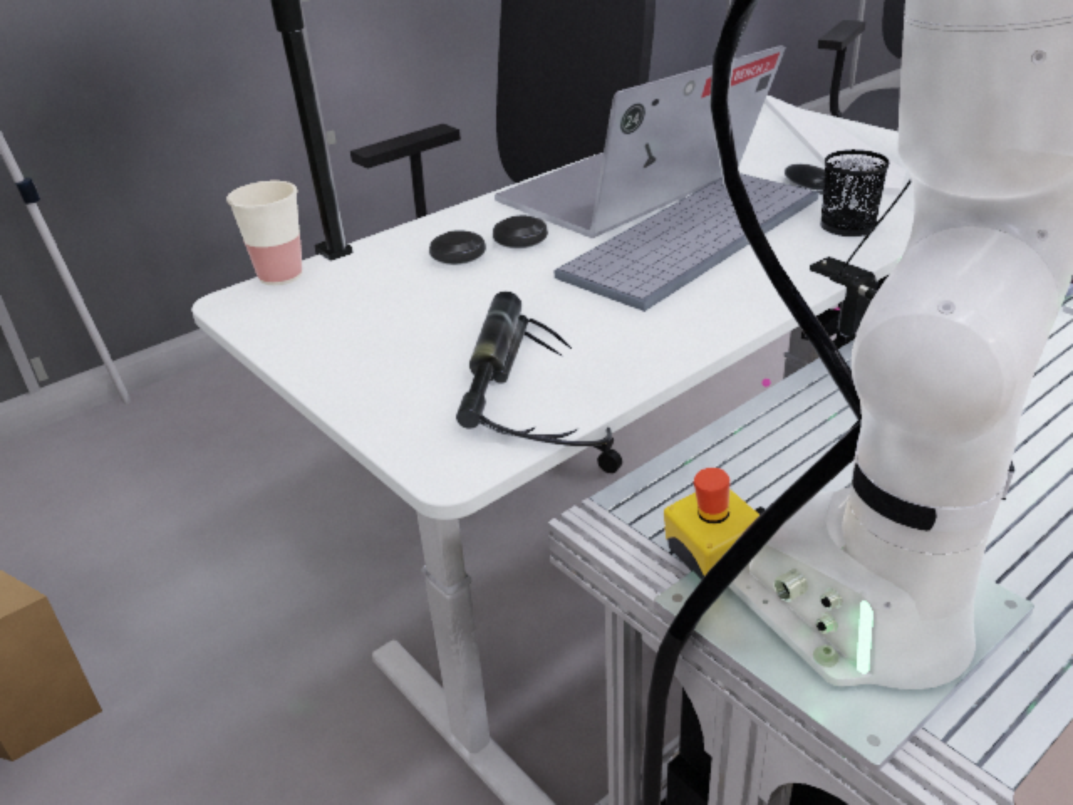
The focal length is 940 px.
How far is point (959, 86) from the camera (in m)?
0.546
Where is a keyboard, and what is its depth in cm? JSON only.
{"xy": [678, 249], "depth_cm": 129.1}
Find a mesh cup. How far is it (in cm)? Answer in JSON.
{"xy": [849, 227], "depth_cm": 134.6}
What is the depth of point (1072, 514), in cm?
98.2
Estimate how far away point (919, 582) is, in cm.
74.4
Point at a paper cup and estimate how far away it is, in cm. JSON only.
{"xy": [277, 218], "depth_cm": 123.7}
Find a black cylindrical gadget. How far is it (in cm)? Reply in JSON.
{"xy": [507, 337], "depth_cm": 108.5}
